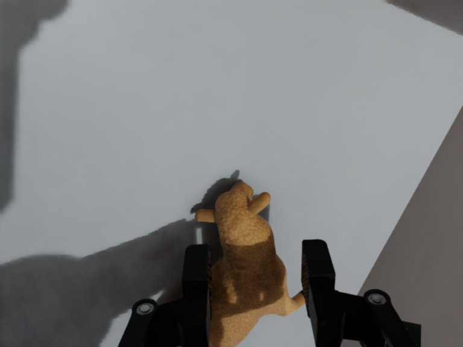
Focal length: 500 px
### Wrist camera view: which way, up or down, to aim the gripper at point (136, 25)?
up

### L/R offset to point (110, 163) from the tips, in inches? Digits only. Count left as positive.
1.8

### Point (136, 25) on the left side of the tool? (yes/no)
yes

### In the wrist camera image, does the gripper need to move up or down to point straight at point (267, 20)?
up

